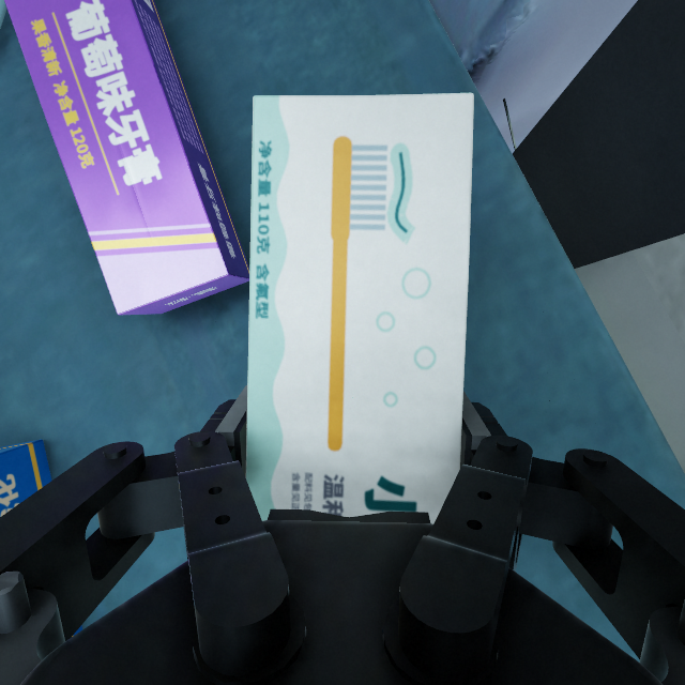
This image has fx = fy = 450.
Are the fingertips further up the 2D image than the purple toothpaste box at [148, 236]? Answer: nope
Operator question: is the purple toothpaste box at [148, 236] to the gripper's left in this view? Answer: yep
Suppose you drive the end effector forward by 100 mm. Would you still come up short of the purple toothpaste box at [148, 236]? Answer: nope
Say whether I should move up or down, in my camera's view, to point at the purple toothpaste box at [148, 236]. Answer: up
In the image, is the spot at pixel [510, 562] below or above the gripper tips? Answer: below
